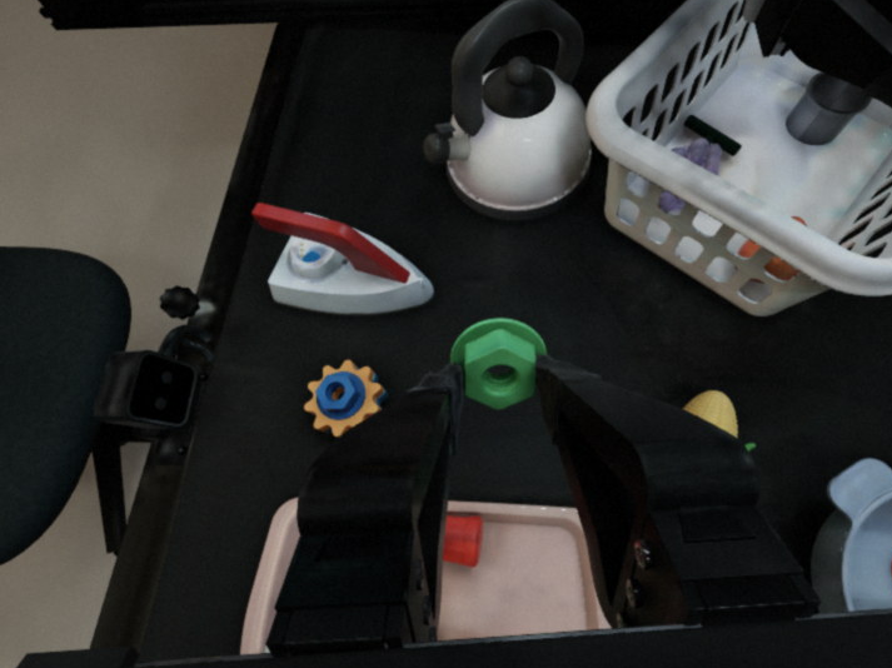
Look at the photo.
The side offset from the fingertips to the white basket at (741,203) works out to 0.134 m right.
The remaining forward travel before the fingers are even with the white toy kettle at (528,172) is 0.220 m.
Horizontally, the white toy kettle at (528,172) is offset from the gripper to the right.
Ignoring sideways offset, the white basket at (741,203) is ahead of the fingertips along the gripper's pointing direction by 0.102 m.
